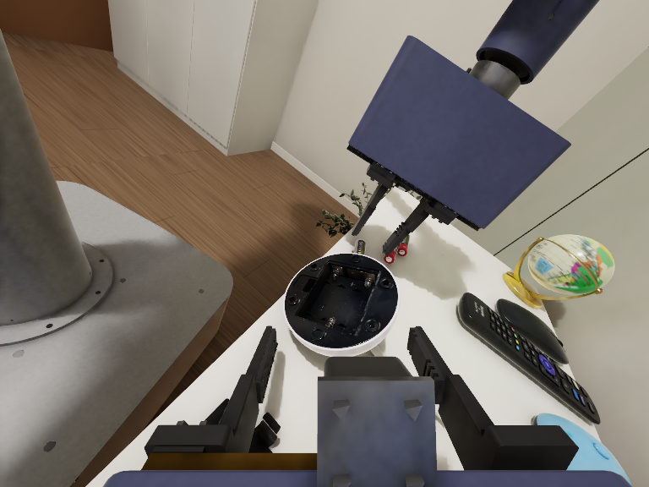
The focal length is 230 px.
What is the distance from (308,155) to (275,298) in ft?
4.26

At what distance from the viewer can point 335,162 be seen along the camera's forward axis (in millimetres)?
1830

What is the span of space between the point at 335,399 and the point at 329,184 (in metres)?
1.95

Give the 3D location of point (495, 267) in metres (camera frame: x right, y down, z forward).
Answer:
(0.349, 0.049, 0.473)

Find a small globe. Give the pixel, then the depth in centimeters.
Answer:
(558, 266), 37.0 centimeters

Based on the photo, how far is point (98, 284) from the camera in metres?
0.51

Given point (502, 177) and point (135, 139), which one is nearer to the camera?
point (502, 177)

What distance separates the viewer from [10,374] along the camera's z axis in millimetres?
384

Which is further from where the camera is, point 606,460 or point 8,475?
point 8,475

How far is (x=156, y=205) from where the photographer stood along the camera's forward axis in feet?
3.69

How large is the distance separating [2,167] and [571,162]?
1.42 meters

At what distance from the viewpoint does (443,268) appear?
1.219 feet

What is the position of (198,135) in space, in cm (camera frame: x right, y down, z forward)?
(-91.6, -78.1, 168.3)

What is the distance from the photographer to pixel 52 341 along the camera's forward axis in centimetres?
43.1

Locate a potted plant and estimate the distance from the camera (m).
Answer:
(349,226), 0.766 m

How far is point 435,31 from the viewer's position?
4.093ft

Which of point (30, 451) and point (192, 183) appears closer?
point (30, 451)

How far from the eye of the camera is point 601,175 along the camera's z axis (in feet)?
2.17

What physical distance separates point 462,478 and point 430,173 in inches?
7.54

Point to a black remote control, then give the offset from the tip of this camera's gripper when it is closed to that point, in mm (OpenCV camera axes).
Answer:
[496, 329], offset (194, 44, 132)
